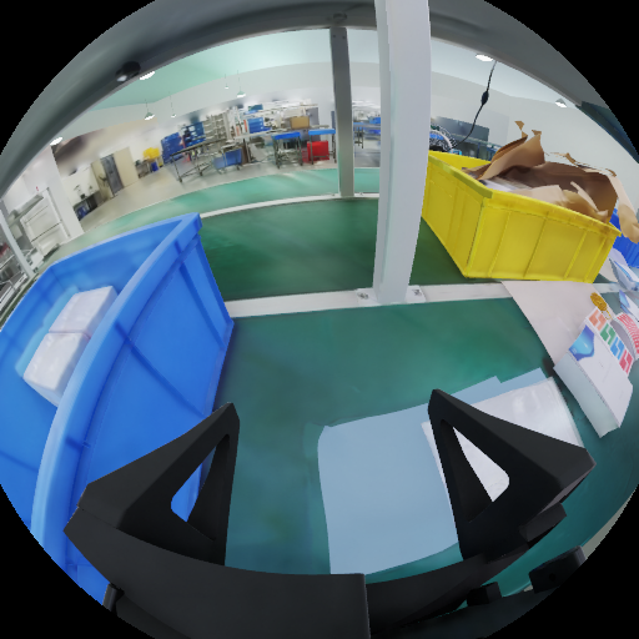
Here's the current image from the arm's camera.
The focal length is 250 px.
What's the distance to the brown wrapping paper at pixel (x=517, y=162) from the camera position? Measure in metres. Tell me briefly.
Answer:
Roughly 0.34 m from the viewpoint.
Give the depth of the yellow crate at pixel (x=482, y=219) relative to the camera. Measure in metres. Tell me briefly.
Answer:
0.30 m or so.
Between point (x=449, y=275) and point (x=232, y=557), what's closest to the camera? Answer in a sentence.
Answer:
Point (x=232, y=557) sits closer.
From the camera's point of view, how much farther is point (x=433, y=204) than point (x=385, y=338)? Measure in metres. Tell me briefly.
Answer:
0.18 m.
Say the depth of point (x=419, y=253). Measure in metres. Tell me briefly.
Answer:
Roughly 0.44 m.
